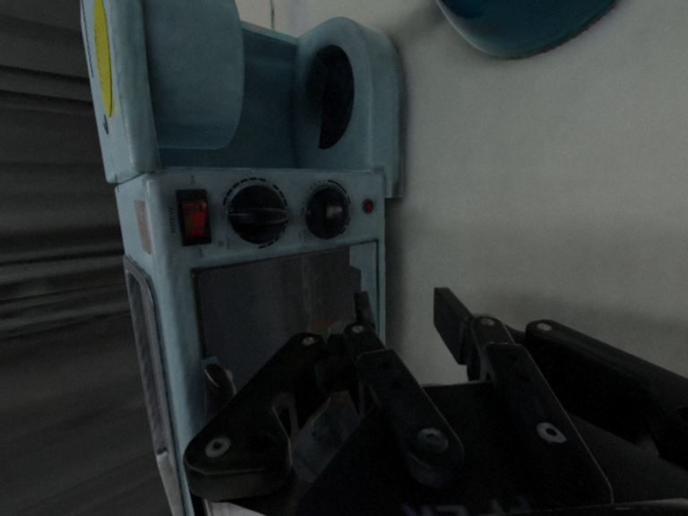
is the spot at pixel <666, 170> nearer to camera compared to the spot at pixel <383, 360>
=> No.
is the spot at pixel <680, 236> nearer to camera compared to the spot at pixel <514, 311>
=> Yes.
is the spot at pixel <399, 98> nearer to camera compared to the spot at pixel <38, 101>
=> Yes.
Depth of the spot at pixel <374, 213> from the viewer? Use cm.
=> 26.9cm.
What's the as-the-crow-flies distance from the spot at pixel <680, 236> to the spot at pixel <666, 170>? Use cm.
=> 3.3cm.
